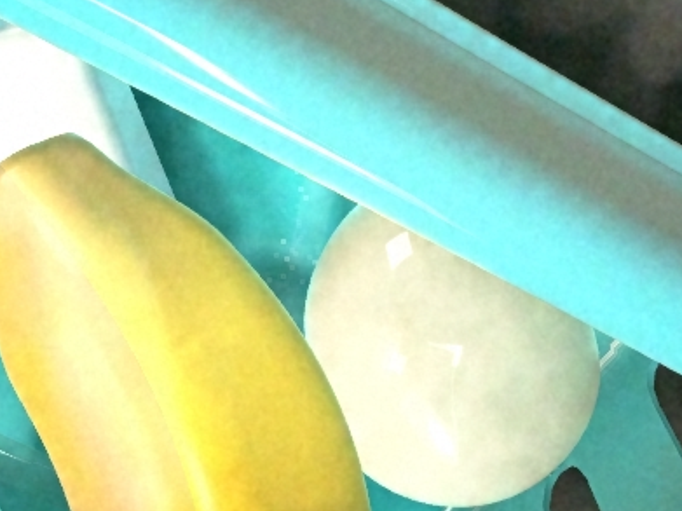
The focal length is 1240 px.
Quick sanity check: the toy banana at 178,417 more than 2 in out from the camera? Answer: yes
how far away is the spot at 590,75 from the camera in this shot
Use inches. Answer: Somewhere near 8.5 in.
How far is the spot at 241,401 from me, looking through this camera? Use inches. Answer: It's about 4.5 in away.
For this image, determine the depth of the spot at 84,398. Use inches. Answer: Close to 4.5 in.
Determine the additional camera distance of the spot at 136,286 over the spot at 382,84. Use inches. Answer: About 1.6 in.
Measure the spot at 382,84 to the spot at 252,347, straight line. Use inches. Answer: Best guess: 2.0 in.
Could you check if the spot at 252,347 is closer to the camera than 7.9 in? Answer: yes
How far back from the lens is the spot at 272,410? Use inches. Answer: 4.6 in.
